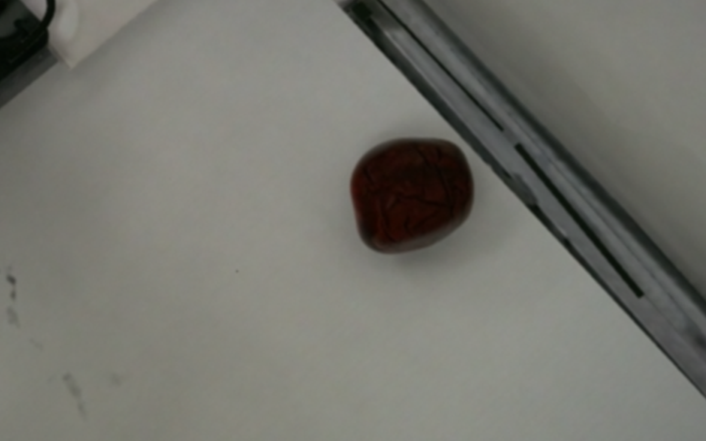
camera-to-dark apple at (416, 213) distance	7.0 feet
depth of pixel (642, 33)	6.7 feet
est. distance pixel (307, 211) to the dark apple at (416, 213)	0.3 feet
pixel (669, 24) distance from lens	6.6 feet
